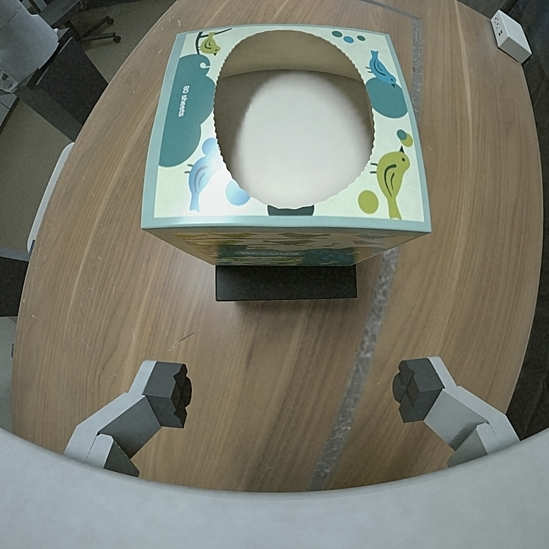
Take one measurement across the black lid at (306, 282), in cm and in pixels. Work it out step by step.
Actual span ≈ 11.2 cm
Edges: (215, 283), (356, 282)
Span in pixels = √((356 - 215)² + (283 - 282)²) = 141 px
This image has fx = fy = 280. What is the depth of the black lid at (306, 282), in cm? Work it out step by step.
Distance = focal length × actual span / span in pixels = 280 × 11.2 / 141 = 22.2 cm
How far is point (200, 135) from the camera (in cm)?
9.8
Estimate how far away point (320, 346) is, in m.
0.298
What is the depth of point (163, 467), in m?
0.286
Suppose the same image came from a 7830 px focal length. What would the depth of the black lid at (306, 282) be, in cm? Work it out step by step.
Distance = focal length × actual span / span in pixels = 7830 × 11.2 / 141 = 622.0 cm
